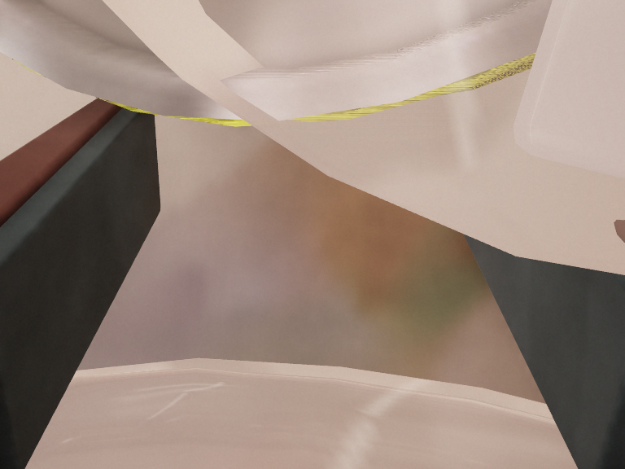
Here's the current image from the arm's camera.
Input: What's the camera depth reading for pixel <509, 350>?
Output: 14.4 centimetres
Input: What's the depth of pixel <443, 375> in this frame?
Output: 14.9 centimetres
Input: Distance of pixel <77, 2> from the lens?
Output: 8.0 centimetres
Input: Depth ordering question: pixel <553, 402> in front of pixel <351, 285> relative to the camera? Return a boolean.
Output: true
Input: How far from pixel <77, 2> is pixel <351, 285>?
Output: 9.4 centimetres
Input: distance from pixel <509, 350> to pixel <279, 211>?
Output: 6.3 centimetres
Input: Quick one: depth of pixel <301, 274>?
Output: 15.9 centimetres
